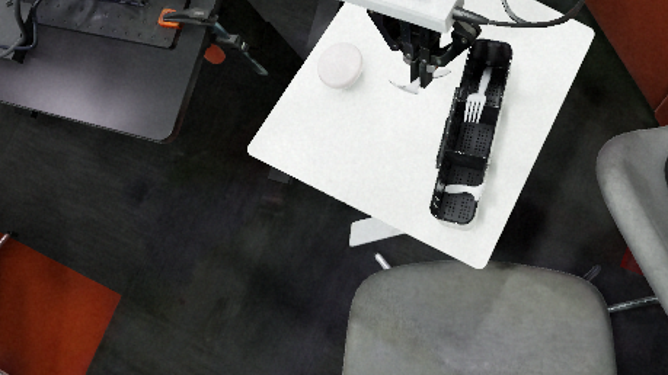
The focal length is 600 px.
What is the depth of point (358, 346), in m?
1.153
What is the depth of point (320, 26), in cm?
167.3
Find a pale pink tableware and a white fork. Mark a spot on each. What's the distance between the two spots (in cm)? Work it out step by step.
Pale pink tableware: at (336, 71), depth ≈ 95.0 cm
White fork: at (480, 95), depth ≈ 82.7 cm
Difference in the image plane ≈ 21.4 cm
Depth difference = 95.0 - 82.7 = 12.3 cm
Distance = √(difference in the image plane² + depth difference²) = √(21.4² + 12.3²) = 24.7 cm
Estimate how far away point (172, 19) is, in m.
0.960
